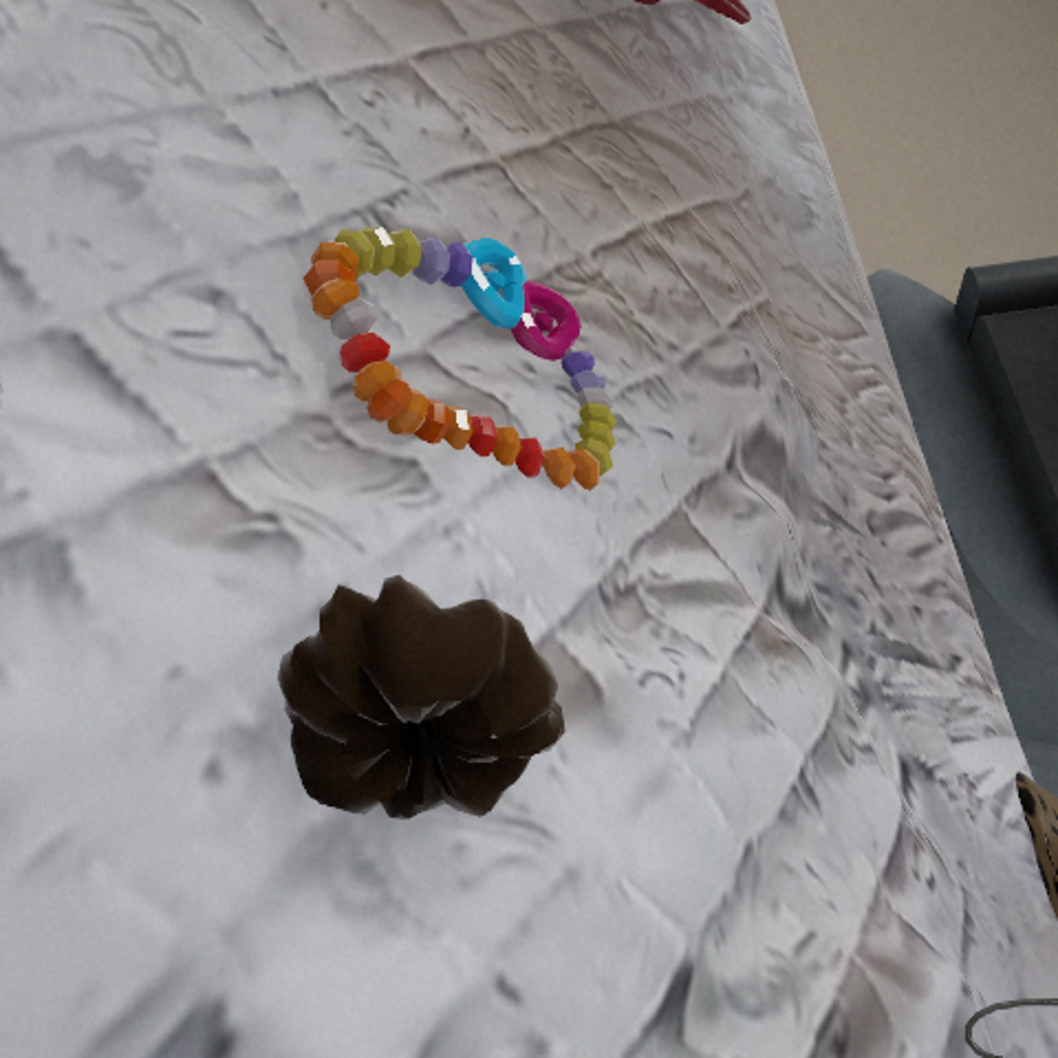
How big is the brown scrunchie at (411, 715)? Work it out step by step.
Real size ≈ 4.0 cm
Opposite edges: (290, 719), (555, 677)
Size in the image = sqrt((555 - 290)^2 + (719 - 677)^2) = 268 px
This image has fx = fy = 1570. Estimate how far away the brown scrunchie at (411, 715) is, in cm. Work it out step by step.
Distance from the camera = focal length * real size / size in the image = 1570 * 4.0 / 268 = 23.4 cm
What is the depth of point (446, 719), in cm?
23.4
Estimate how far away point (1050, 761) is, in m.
0.836
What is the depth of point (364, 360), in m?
0.297
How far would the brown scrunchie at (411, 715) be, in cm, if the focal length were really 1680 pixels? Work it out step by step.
Distance from the camera = focal length * real size / size in the image = 1680 * 4.0 / 268 = 25.1 cm
